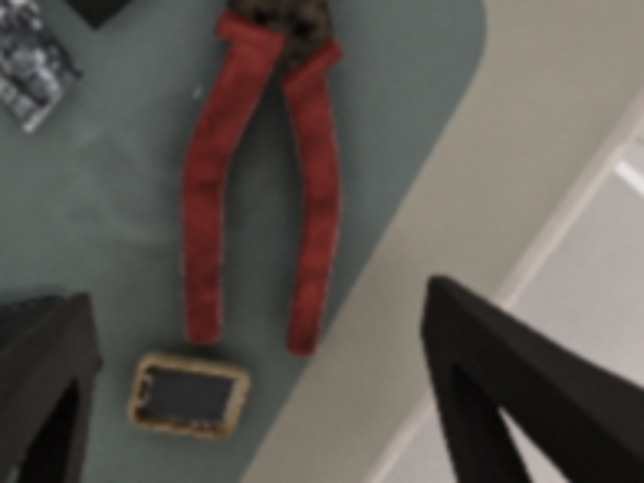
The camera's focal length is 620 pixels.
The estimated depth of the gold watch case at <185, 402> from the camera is 9.5 in.
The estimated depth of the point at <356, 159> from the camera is 7.8 in.
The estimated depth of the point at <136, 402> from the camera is 9.3 in.
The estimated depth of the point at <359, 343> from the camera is 9.6 in.
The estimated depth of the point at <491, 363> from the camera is 3.6 in.
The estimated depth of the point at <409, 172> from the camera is 8.0 in.
